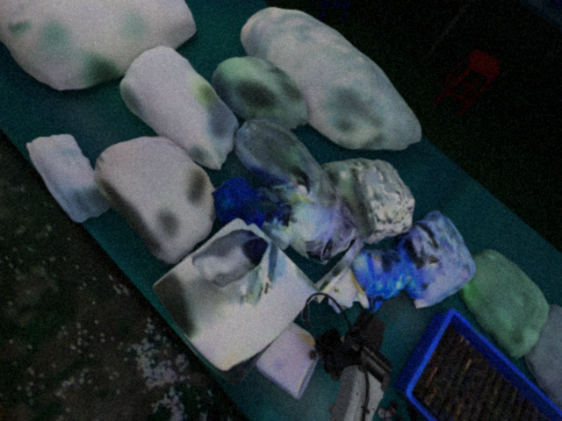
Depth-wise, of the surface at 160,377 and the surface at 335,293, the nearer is the surface at 335,293.
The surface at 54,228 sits 1.49 m from the camera.
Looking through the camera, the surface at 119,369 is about 1.31 m away.
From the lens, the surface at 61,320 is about 1.34 m away.
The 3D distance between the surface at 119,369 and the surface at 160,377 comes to 0.20 m.
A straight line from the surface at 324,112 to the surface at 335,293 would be 0.67 m long.
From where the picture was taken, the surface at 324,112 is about 1.00 m away.
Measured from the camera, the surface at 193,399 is 1.31 m away.
